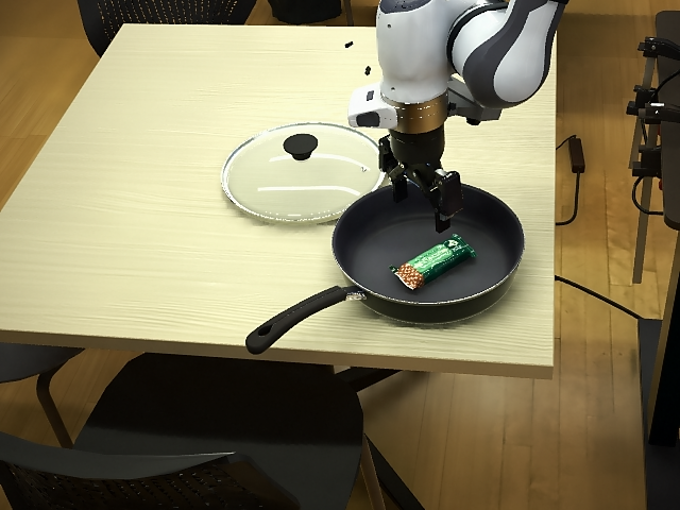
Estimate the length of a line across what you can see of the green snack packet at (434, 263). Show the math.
True size: about 4.3 cm
Edges: (428, 250), (440, 276)
Size in pixels = sqrt((440 - 428)^2 + (276 - 250)^2) = 29 px
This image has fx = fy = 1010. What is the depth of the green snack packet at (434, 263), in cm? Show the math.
Distance = focal length * true size / size in pixels = 1010 * 4.3 / 29 = 149.8 cm
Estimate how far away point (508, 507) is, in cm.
200.6
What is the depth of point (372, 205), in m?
1.555
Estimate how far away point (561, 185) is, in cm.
279.1
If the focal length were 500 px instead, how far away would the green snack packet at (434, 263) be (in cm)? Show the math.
Distance = focal length * true size / size in pixels = 500 * 4.3 / 29 = 74.1 cm
